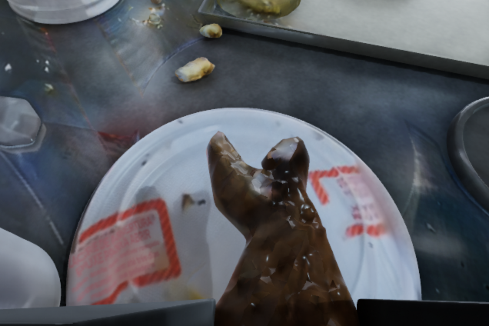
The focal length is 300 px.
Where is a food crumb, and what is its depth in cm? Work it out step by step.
Location: (191, 71)
Edges: (178, 78), (210, 62)
Size in pixels = √((210 − 178)² + (78 − 62)²) = 36 px
Physical size ≈ 2.6 cm
Depth = focal length × physical size / size in pixels = 300 × 2.6 / 36 = 21.7 cm
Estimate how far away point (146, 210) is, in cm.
16.2
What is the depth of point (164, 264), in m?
0.148
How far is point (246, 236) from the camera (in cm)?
9.6
